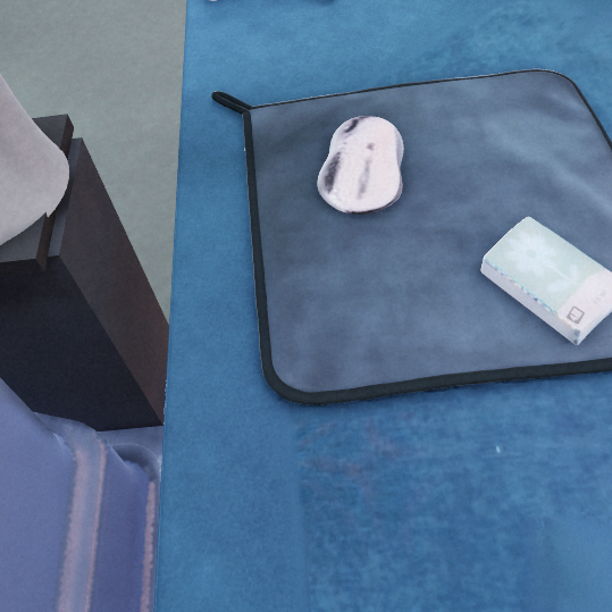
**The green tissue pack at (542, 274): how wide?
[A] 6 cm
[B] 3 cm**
A

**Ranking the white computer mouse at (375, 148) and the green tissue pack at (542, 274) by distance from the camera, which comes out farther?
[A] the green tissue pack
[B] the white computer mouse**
B

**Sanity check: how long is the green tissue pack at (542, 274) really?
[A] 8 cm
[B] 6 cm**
A

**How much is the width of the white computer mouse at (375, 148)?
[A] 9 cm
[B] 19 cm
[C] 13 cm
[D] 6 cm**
D

